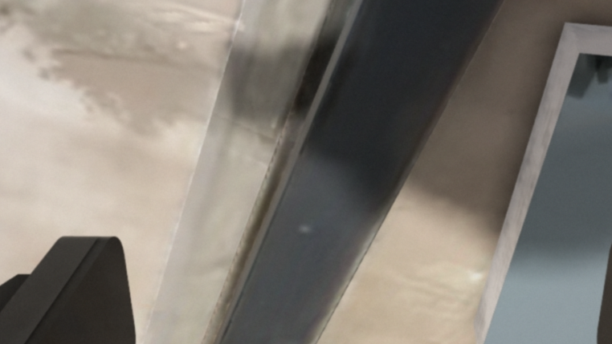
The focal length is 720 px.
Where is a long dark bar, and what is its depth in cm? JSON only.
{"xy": [370, 93], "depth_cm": 20.0}
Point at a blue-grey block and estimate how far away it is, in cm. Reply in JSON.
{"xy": [597, 127], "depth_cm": 22.2}
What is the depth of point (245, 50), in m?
0.222
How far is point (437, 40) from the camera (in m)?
0.189
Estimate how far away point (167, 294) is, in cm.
29.2
